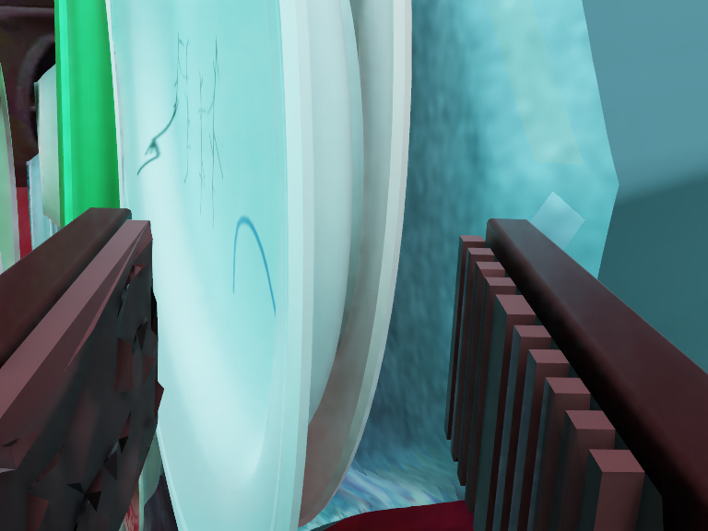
Tell me the distance between the camera and the pale plate @ [116, 102].
30.8 cm
Measure how far the pale plate @ [116, 102] and the point at [282, 368] are from each other.
24.2 cm
What's the depth to the point at [314, 62]?
10.8 cm
